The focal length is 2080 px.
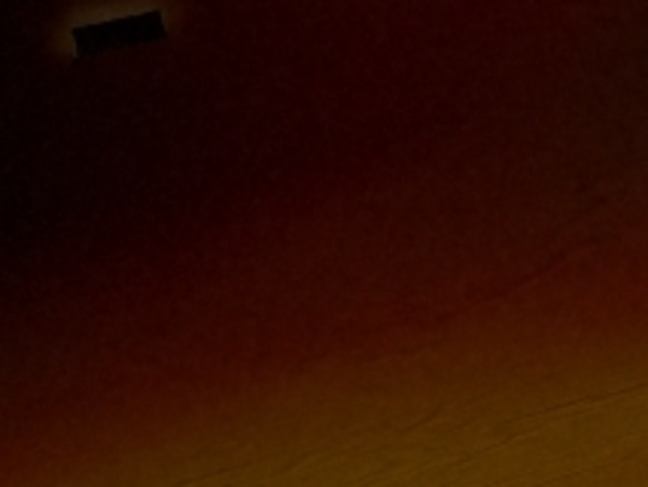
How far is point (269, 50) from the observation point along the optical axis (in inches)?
6.55

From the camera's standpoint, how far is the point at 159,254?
0.663ft

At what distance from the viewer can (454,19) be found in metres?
0.17

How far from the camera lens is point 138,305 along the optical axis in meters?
0.21

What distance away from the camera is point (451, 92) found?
0.18 metres

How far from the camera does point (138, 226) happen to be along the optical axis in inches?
7.63

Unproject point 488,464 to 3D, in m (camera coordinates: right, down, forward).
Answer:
(0.026, 0.035, 0.333)

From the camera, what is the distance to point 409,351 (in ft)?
0.85

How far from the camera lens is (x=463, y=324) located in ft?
0.84

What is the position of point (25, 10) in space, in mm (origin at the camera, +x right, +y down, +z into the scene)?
(-21, -17, 149)

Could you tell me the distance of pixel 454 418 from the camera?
0.30 m

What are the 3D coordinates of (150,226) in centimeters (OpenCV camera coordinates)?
(-1.6, -0.2, 19.5)
